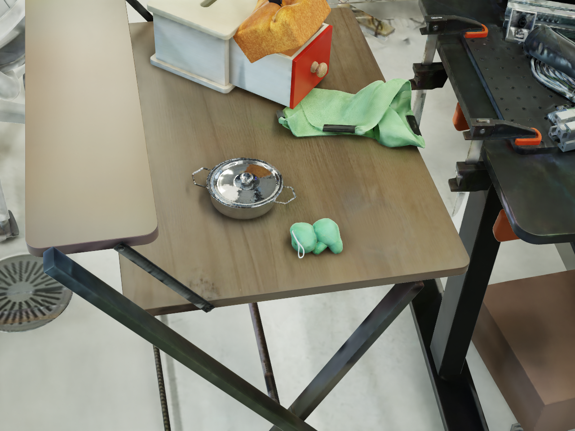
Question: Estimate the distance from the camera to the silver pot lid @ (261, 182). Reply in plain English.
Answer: I'd estimate 1.19 meters.

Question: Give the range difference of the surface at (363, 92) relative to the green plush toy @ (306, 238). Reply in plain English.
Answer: Looks like 0.20 meters.

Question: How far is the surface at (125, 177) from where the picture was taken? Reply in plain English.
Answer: Maybe 1.05 meters.

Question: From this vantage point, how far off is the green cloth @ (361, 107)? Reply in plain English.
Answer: Roughly 1.32 meters from the viewpoint.

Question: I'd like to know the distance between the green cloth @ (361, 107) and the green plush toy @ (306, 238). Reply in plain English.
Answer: It comes to 0.28 meters.

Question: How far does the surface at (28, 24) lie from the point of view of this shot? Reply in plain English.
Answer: 1.27 meters from the camera.

